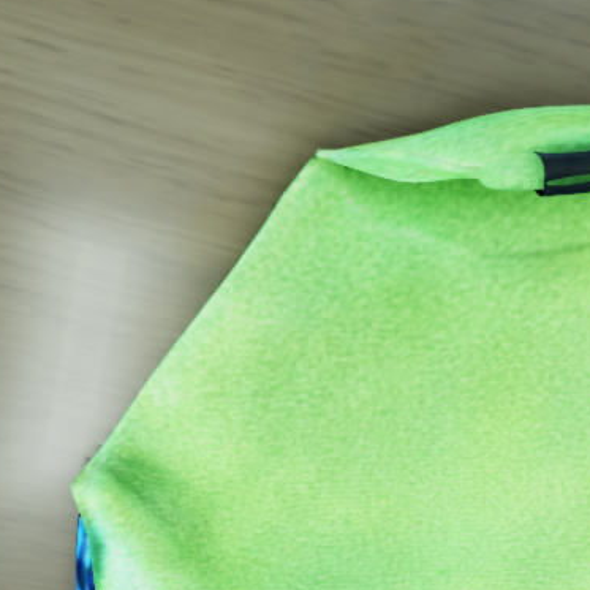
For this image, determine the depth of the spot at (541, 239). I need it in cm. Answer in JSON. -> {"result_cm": 15}
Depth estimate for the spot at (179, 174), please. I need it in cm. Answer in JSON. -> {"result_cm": 13}
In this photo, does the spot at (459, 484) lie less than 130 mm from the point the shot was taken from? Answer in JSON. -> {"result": false}
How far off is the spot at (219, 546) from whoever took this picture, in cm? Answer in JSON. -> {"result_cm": 17}
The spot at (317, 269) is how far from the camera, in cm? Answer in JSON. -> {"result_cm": 14}
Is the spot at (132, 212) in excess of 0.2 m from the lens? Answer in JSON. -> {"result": false}
